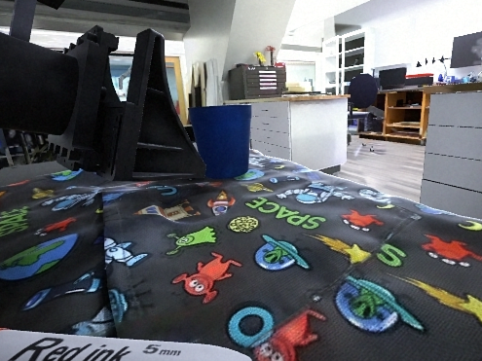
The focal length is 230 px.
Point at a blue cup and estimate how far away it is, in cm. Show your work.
Position in the image: (229, 149)
Edge pixels: (219, 106), (223, 179)
Size in the image = √((223 − 219)² + (179 − 106)²) = 73 px
Actual size ≈ 8.3 cm
Distance = focal length × actual size ÷ size in the image = 230 × 8.3 ÷ 73 = 26.2 cm
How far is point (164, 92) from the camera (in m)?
0.167
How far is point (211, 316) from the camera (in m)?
0.096
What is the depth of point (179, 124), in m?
0.185
